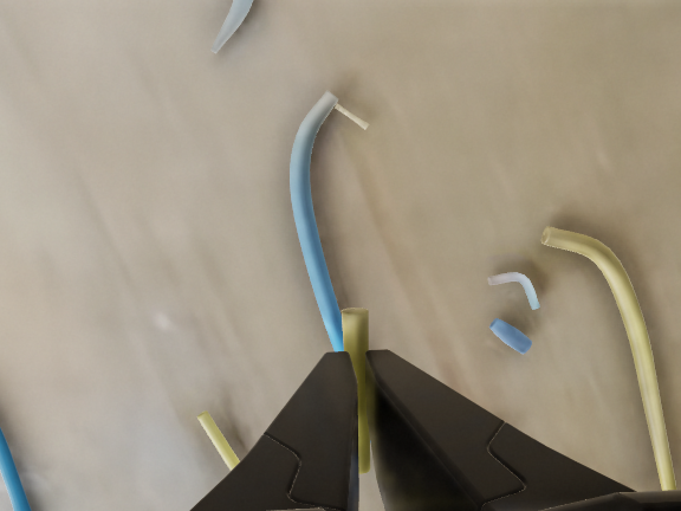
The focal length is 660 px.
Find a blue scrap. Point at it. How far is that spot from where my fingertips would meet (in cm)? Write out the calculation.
Where the fingertips would meet: pixel (352, 381), depth ≈ 11.3 cm
Blue scrap: pixel (519, 344), depth ≈ 16.1 cm
Forward = object depth − fingertip depth = 16.1 − 11.3 = 4.8 cm
Right of the fingertips ≈ 4.5 cm
Down from the fingertips ≈ 0.0 cm
Straight-line distance = √(forward² + right² + down²) = √(4.8² + 4.5² + 0.0²) = 6.6 cm
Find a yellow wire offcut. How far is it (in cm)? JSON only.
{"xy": [634, 325], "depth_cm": 16.1}
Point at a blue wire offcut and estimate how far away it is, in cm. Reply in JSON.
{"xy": [323, 293], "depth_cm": 15.9}
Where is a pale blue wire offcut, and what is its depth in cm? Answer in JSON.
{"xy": [238, 6], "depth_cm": 15.5}
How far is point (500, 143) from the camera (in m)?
0.163
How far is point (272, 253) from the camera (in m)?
0.164
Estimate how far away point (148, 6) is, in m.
0.160
